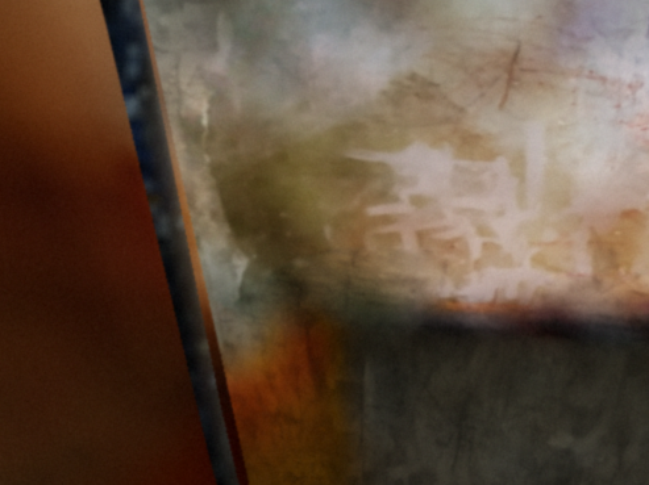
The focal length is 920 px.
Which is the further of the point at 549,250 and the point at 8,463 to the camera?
the point at 8,463

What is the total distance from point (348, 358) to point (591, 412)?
376 mm

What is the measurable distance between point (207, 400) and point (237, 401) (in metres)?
0.12

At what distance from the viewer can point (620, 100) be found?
3.225 ft

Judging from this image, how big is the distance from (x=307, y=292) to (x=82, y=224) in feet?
1.03

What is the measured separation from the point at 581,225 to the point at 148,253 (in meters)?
0.56

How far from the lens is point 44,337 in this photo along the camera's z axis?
139.5 cm

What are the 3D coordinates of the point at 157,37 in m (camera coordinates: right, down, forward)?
(-0.181, -0.222, 1.002)

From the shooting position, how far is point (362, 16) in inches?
37.47

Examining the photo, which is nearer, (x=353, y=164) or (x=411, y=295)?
(x=353, y=164)

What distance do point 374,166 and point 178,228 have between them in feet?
0.86

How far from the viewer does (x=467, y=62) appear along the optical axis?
3.196 ft

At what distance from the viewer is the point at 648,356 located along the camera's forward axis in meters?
1.27

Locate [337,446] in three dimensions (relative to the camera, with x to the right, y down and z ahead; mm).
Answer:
(22, 340, 1525)

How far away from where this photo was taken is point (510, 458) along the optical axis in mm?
1485

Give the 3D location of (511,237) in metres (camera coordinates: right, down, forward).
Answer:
(0.232, -0.006, 1.142)

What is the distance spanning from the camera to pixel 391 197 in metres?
1.12

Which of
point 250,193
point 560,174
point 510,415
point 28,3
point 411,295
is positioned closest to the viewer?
point 28,3

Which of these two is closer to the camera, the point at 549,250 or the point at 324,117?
the point at 324,117

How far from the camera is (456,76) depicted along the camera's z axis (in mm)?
989

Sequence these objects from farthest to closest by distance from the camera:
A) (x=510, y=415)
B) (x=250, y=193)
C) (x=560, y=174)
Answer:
(x=510, y=415) > (x=250, y=193) > (x=560, y=174)

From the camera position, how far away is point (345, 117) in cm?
104.5

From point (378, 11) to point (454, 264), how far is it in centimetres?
37.8
